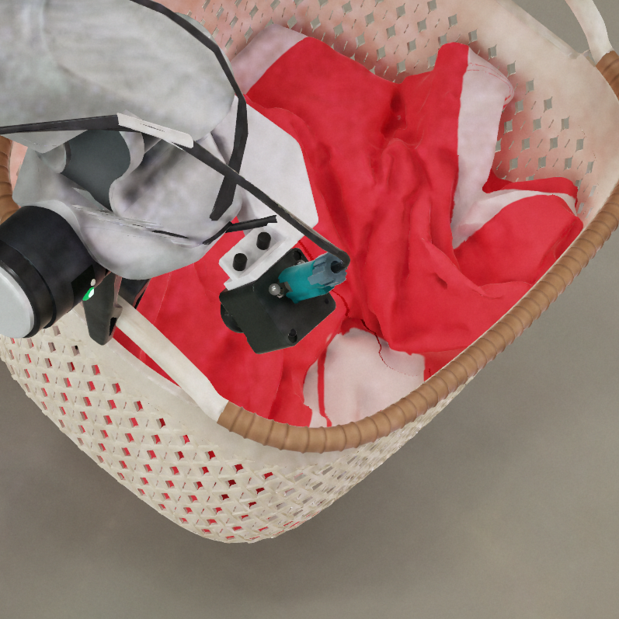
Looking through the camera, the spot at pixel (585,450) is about 5.4 feet away.
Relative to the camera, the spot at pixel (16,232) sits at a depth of 4.0 feet.
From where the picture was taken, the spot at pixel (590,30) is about 4.9 feet away.
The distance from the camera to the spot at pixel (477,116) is 4.9 feet.
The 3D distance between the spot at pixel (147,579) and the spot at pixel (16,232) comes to 1.2 feet.
